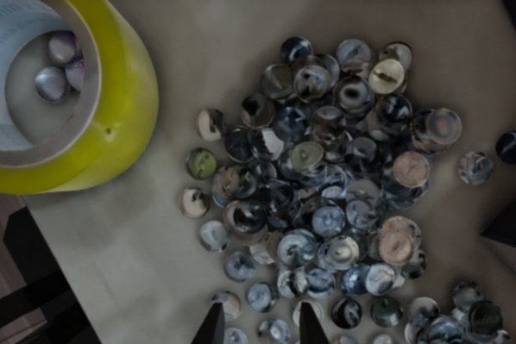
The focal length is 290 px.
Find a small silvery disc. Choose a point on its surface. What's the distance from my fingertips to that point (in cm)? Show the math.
Where the fingertips would meet: pixel (262, 311), depth ≈ 11.4 cm
Small silvery disc: pixel (56, 84), depth ≈ 17.9 cm
Ahead = object depth − fingertip depth = 17.9 − 11.4 = 6.5 cm
Right of the fingertips ≈ -12.7 cm
Down from the fingertips ≈ -11.2 cm
Straight-line distance = √(ahead² + right² + down²) = √(6.5² + (-12.7)² + (-11.2)²) = 18.1 cm
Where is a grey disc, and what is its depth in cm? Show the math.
Position in the image: (358, 90)
Edge pixels: (335, 92), (371, 92)
Size in pixels = 371 − 335 = 36 px
Actual size ≈ 2.0 cm
Depth = focal length × actual size / size in pixels = 290 × 2.0 / 36 = 16.1 cm
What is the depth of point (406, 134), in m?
0.171
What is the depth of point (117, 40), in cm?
14.0
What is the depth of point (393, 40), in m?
0.174
